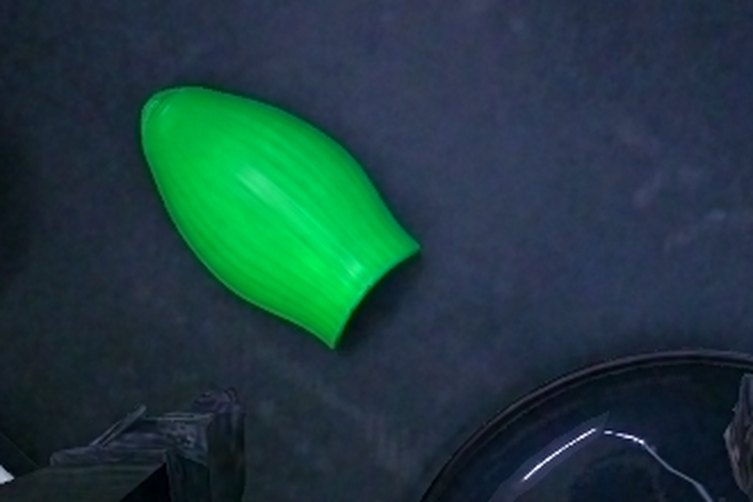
Does the direction the gripper faces take it within 0.76 inches of the spot at <265, 208>?
Answer:
No
What forward advance puts the fingertips level with the spot at <400, 94>? Report lengths in inches. Roughly is fine. Reply in plain English.
Answer:
I'd say 3 inches.
